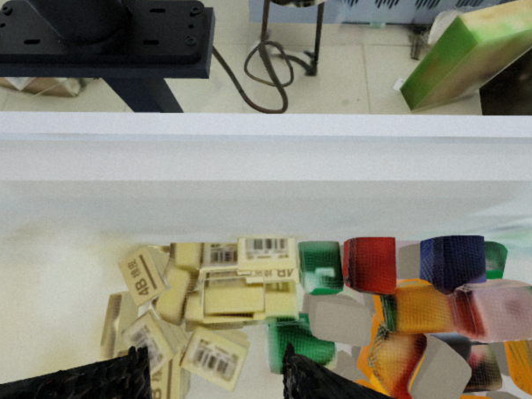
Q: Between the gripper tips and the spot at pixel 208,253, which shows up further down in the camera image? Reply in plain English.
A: The gripper tips are further down in the camera image.
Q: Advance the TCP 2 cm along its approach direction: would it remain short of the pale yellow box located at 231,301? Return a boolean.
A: True
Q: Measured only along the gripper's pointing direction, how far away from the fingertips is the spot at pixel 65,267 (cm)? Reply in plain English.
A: Around 2.7 cm to go.
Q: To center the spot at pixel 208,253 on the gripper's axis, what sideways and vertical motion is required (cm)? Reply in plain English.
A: Shift 2.0 cm to the left and 2.9 cm up.
